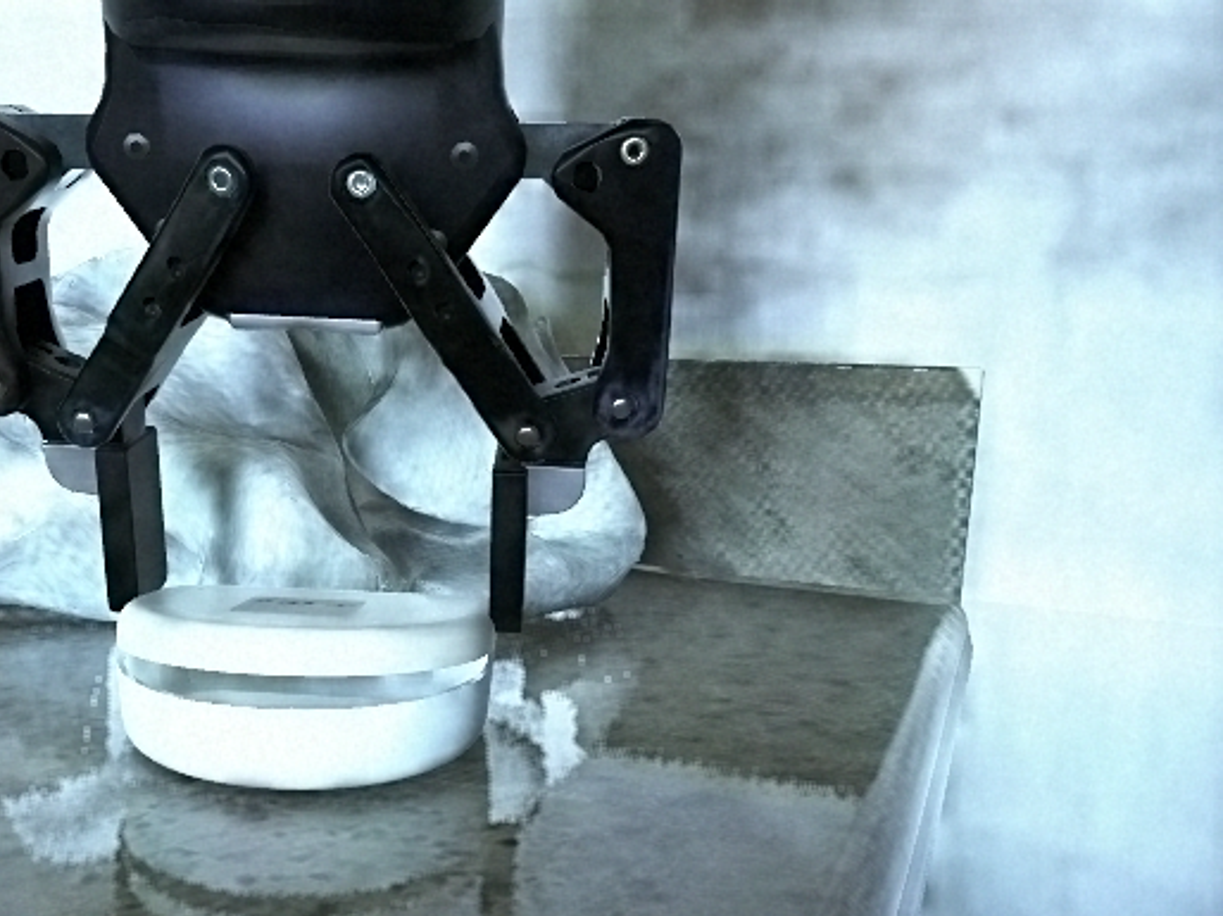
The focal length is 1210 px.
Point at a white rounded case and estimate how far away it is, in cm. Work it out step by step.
Position in the image: (262, 650)
Endpoints: (119, 680), (489, 697)
Size in the image = √((489 − 119)² + (697 − 680)²) = 370 px
Real size ≈ 7.4 cm
Distance from the camera = focal length × real size / size in the image = 1210 × 7.4 / 370 = 24.2 cm
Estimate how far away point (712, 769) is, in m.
0.25
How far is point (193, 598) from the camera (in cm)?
26.1
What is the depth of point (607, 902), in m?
0.19
